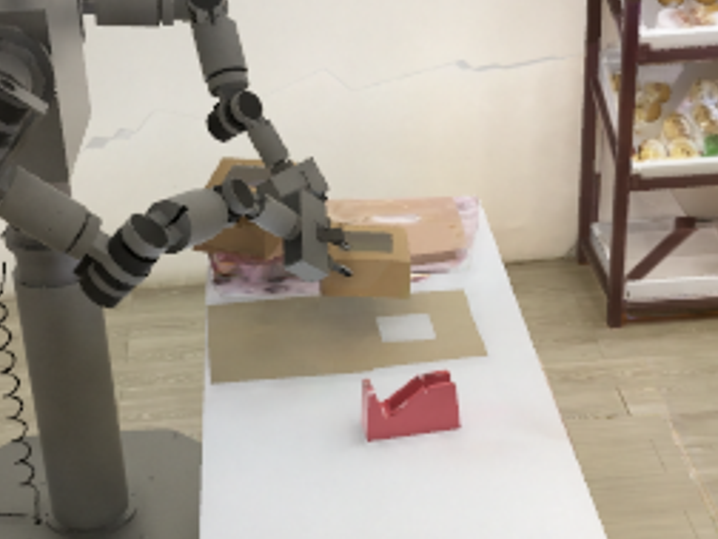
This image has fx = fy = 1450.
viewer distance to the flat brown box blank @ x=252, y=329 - 2.72 m
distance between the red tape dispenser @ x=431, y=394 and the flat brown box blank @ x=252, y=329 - 0.49 m
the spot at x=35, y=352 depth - 2.66 m
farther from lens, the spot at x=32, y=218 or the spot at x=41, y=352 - the spot at x=41, y=352
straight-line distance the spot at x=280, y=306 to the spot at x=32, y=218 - 0.76 m
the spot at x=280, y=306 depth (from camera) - 2.79 m
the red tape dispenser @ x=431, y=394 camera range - 2.37 m
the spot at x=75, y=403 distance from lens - 2.70 m
